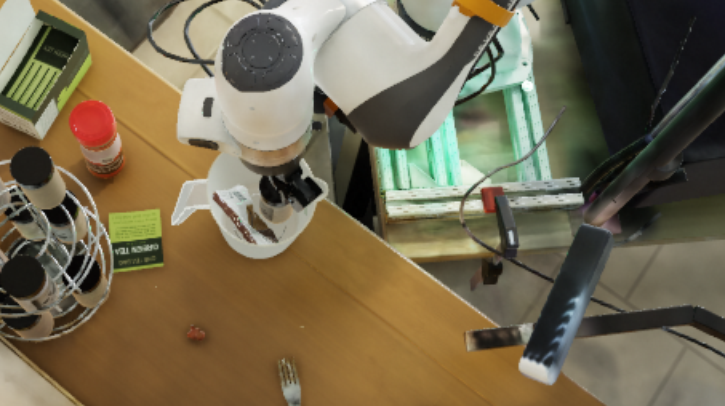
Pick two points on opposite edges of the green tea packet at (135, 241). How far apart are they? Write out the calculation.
Actual span ≈ 7.2 cm
Endpoints: (133, 212), (138, 268)
Span in the image = √((138 − 133)² + (268 − 212)²) = 56 px
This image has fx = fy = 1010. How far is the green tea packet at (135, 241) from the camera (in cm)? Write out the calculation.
Depth = focal length × actual span / span in the image = 1010 × 7.2 / 56 = 129.9 cm
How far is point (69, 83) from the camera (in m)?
1.326
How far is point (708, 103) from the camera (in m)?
1.021
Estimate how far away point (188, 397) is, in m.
1.207
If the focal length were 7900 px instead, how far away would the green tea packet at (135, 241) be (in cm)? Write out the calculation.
Depth = focal length × actual span / span in the image = 7900 × 7.2 / 56 = 1015.7 cm
